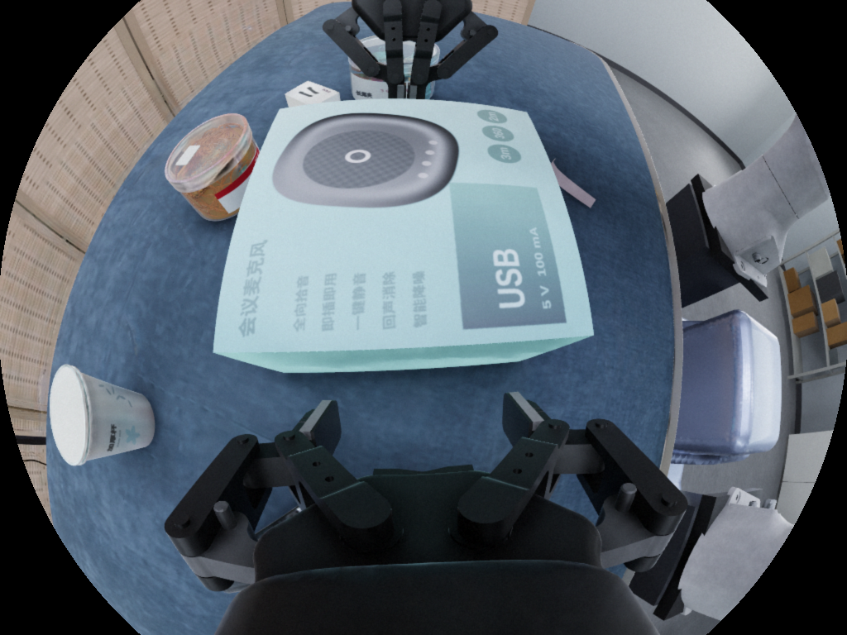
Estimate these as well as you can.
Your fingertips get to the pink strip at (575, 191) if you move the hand 16.3cm to the right, 16.7cm up and 12.7cm forward.
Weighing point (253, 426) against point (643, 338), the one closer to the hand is point (253, 426).
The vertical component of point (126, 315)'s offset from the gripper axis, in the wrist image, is 4.6cm up.
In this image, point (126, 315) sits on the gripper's left.
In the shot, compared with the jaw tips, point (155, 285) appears higher.
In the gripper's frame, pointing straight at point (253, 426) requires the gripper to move down.
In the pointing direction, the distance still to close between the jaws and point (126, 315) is 5.2cm.
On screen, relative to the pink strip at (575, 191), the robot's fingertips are lower.
